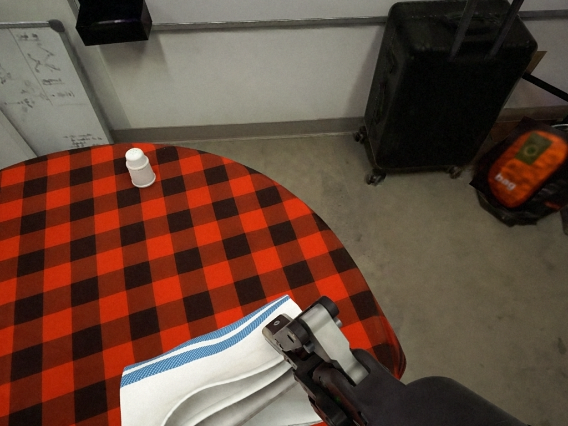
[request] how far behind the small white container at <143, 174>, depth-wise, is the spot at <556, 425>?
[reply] 1.5 ft
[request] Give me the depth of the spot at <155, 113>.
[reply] 5.3 ft
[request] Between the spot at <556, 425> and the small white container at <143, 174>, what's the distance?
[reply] 4.5 ft
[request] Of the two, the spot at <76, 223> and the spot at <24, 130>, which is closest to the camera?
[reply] the spot at <76, 223>
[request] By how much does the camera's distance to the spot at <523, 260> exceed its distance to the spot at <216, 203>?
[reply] 2.5 ft
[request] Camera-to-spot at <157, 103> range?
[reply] 5.2 ft
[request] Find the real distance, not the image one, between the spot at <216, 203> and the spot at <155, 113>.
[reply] 3.7 ft
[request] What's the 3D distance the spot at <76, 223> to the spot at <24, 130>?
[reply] 3.9 ft
